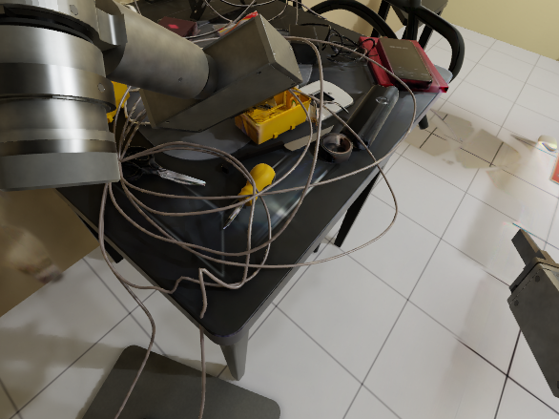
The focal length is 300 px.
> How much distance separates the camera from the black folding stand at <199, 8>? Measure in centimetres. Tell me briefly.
66.2 cm or so.
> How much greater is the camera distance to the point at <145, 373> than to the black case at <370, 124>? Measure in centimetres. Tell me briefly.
By about 39.6 cm.
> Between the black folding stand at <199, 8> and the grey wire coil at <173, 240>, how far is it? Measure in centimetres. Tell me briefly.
~59.0 cm
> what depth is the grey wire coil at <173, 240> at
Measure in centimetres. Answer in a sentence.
That's 31.7 cm.
